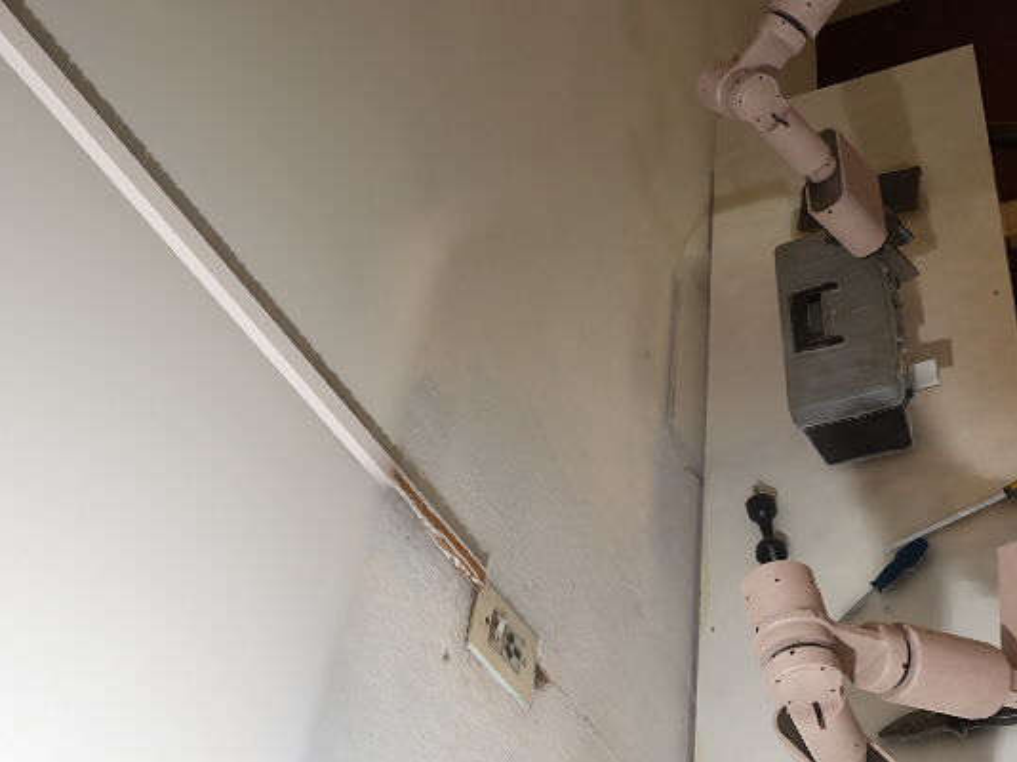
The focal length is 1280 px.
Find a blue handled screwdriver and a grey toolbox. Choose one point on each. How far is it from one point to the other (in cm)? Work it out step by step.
Blue handled screwdriver: at (897, 568), depth ≈ 151.0 cm
Grey toolbox: at (850, 368), depth ≈ 157.3 cm
Difference across the image ≈ 24.2 cm
Depth difference = 157.3 − 151.0 = 6.3 cm
Distance = √(difference across the image² + depth difference²) = √(24.2² + 6.3²) = 25.0 cm
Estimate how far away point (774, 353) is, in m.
1.83
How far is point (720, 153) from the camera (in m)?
2.17
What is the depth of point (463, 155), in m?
1.28
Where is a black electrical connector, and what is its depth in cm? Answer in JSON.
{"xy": [762, 503], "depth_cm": 163.3}
